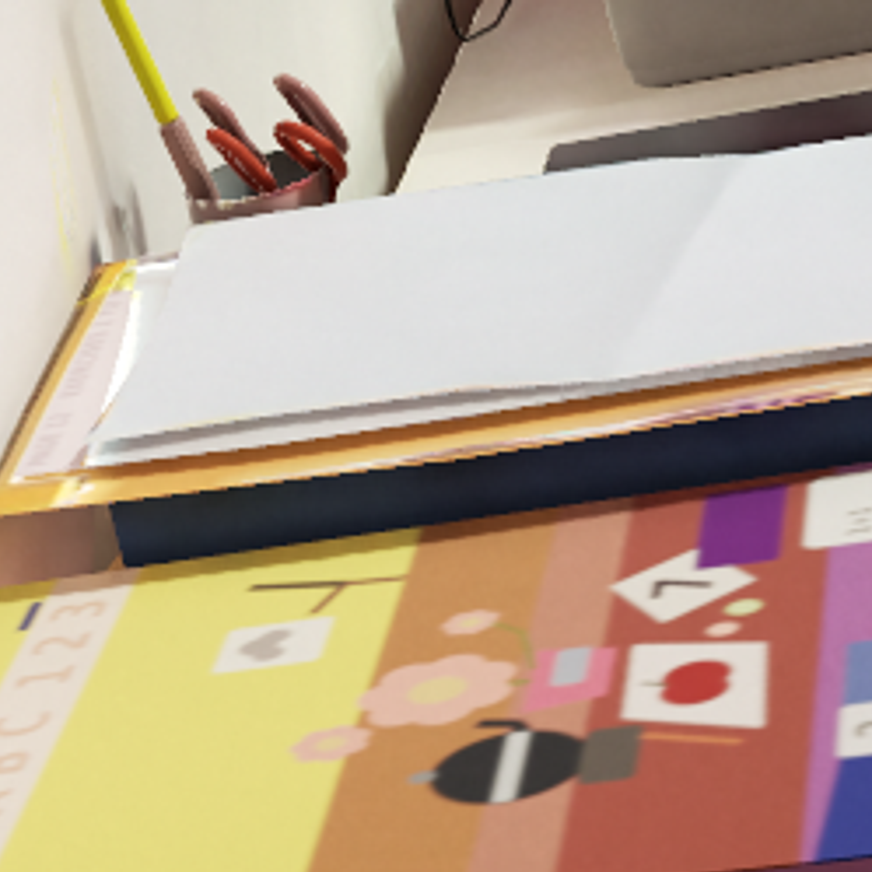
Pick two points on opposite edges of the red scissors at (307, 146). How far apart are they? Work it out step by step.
Physical span ~ 3.2 cm
Edges: (283, 119), (339, 182)
Span in pixels = sqrt((339 - 283)**2 + (182 - 119)**2) = 84 px
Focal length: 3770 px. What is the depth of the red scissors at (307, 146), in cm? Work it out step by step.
Distance from the camera = focal length * physical span / span in pixels = 3770 * 3.2 / 84 = 143.6 cm
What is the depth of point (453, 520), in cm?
114.6
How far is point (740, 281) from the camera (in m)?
1.182
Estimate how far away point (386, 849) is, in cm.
94.5
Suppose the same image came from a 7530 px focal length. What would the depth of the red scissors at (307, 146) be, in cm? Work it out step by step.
Distance from the camera = focal length * physical span / span in pixels = 7530 * 3.2 / 84 = 286.9 cm
